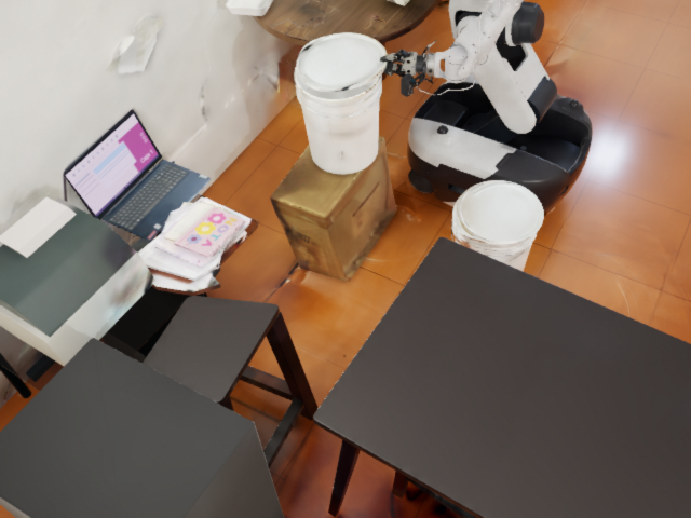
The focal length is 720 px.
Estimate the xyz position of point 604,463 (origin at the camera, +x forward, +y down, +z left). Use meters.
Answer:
(1.638, 0.468, -0.591)

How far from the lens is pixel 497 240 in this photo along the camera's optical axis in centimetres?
253.2

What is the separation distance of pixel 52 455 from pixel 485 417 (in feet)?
3.489

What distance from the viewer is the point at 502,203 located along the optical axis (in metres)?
2.638

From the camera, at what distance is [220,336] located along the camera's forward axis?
6.555ft

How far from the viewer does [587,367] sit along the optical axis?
1793 millimetres

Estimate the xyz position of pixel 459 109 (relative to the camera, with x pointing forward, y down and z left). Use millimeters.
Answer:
(3224, -673, -513)

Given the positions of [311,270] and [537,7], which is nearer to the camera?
[537,7]

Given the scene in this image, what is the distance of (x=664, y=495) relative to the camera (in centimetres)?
158.6

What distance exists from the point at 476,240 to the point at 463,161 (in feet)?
1.493

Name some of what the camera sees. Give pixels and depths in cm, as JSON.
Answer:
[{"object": "torn paper", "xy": [144, 45], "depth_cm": 257.7}, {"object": "pink notebook", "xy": [217, 222], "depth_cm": 249.7}, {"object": "dark blue open laptop", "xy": [117, 174], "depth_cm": 263.8}, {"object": "brown cardboard box", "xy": [341, 210], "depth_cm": 268.4}]

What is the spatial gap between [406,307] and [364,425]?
36.3 centimetres

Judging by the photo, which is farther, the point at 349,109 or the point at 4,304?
the point at 349,109

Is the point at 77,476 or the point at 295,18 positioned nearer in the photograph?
the point at 77,476

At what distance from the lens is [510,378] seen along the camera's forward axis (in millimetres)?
1783

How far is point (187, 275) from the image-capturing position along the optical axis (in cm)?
239.2

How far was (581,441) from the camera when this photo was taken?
5.485 ft

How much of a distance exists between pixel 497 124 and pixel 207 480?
1.877 metres
